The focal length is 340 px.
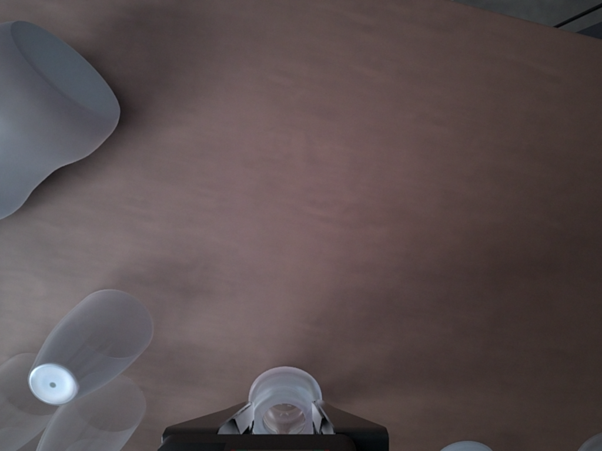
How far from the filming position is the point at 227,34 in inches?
6.33

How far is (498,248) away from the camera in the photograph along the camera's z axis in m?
0.186

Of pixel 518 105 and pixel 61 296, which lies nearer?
pixel 518 105

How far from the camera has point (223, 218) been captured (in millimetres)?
181

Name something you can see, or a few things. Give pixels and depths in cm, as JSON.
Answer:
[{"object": "translucent cap", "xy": [115, 325], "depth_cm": 17.0}]

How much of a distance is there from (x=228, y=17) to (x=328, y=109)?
6.3cm

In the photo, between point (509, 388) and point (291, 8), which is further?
point (509, 388)

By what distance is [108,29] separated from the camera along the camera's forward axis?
160 mm

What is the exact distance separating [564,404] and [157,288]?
0.837 ft

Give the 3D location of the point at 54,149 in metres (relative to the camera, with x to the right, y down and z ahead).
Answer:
(-0.097, -0.030, 0.133)

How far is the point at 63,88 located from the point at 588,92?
0.236m

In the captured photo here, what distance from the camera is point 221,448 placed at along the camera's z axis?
0.389ft

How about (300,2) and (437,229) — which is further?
(437,229)

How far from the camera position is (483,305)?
0.193 metres

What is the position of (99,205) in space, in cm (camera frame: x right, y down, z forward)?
(-10.7, -1.1, 18.0)

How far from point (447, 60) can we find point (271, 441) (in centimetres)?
18.2

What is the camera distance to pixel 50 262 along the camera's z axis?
187 millimetres

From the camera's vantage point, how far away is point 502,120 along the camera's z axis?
17.0 cm
